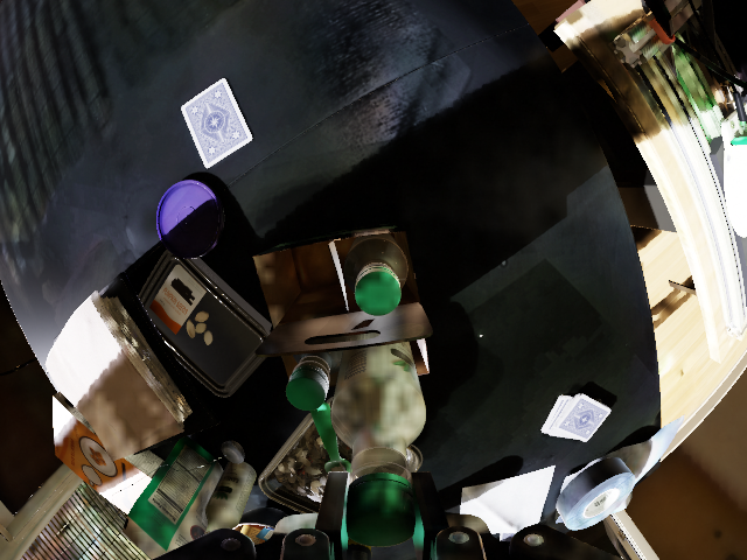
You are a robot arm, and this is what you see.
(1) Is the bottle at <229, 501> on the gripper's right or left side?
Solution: The bottle at <229, 501>? left.
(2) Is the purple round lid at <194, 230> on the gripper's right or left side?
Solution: The purple round lid at <194, 230>? left.
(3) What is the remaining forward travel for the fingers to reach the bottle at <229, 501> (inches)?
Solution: Roughly 9.1 inches.
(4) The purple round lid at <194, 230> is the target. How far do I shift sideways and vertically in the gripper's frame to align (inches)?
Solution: Shift 7.9 inches left and 5.8 inches up.
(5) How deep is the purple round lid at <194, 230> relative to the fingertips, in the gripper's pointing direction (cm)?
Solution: Around 20.8 centimetres forward.
